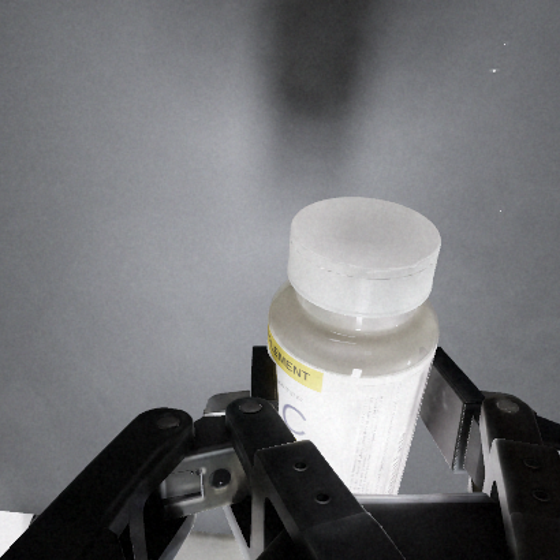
Question: How far off is pixel (426, 109) from whoever took this picture?
A) 28.4 cm
B) 41.5 cm
Answer: A

Question: Relative to the camera, is pixel (559, 495) farther off than pixel (212, 493)?
A) No
B) Yes
Answer: A

Question: Could you check if pixel (346, 145) is closer to the camera than 20 cm?
A) Yes
B) No
Answer: B

Question: Which is nearest the camera out of pixel (366, 90) and pixel (309, 542)?
A) pixel (309, 542)
B) pixel (366, 90)
Answer: A

Question: In the actual world, pixel (426, 109) is how far from pixel (212, 493)?
A) 23.7 cm
B) 48.7 cm
Answer: A

Question: How far away does pixel (141, 439) sit from the point where this was shot?
A) 10.8 cm
B) 21.2 cm
C) 15.1 cm
D) 29.6 cm
Answer: A

Question: In the actual world, pixel (559, 495) is how far from pixel (141, 439)?
A) 15.3 cm
B) 7.8 cm
Answer: B

